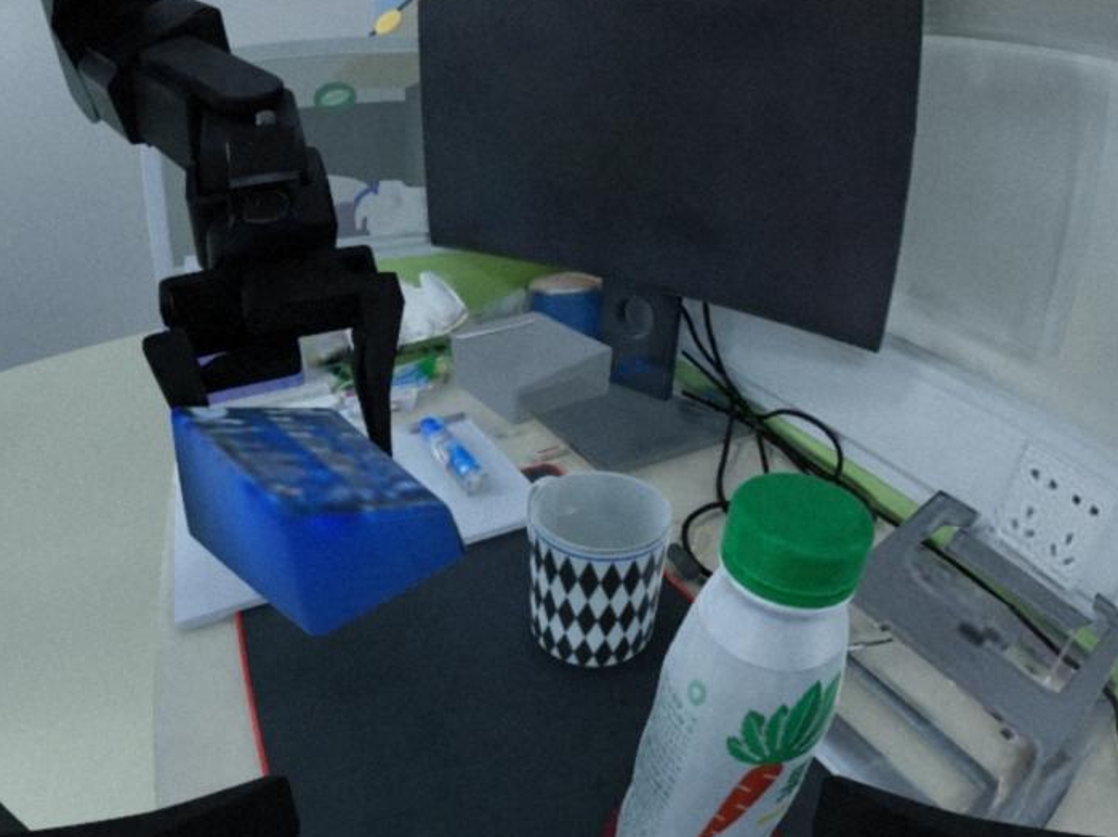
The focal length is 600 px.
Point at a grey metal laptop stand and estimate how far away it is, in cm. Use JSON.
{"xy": [1049, 732], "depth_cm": 23.7}
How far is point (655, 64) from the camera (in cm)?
43.3
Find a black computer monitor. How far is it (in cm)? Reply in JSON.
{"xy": [785, 130], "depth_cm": 39.3}
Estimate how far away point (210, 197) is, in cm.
23.7
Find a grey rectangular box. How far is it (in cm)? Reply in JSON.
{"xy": [518, 368], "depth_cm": 64.0}
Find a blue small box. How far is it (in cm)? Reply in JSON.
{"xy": [244, 480], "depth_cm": 17.6}
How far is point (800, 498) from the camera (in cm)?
14.8
